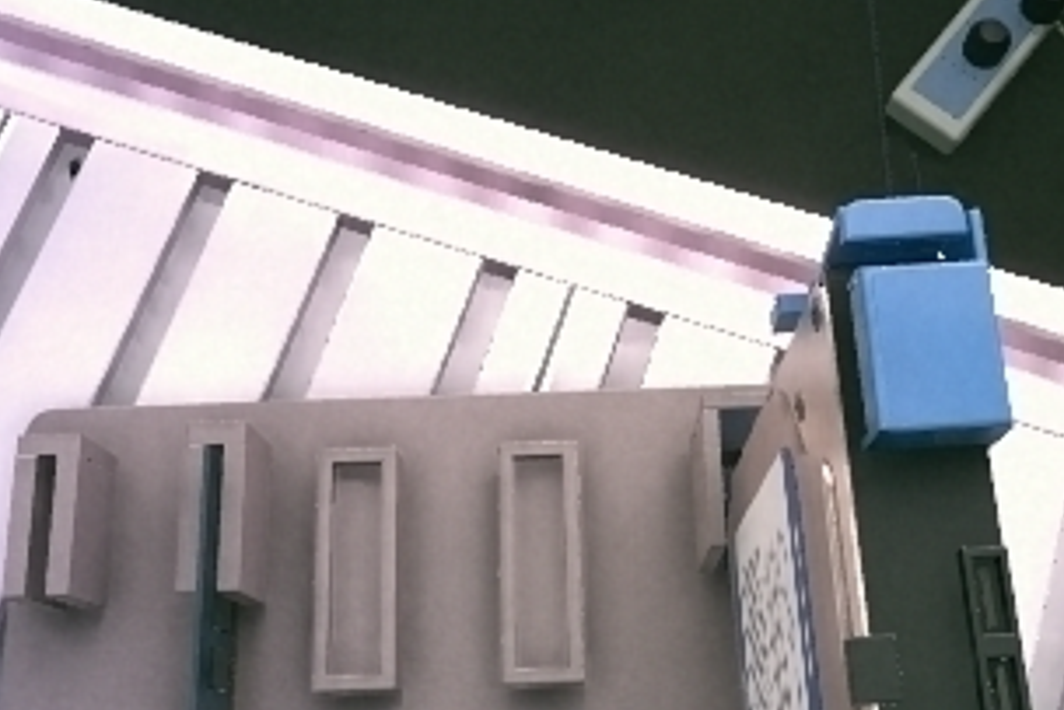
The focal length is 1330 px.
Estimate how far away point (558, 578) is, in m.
0.310
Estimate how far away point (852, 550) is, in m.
0.174
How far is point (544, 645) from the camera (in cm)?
30.5
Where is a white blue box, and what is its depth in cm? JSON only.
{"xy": [967, 64], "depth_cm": 122.6}
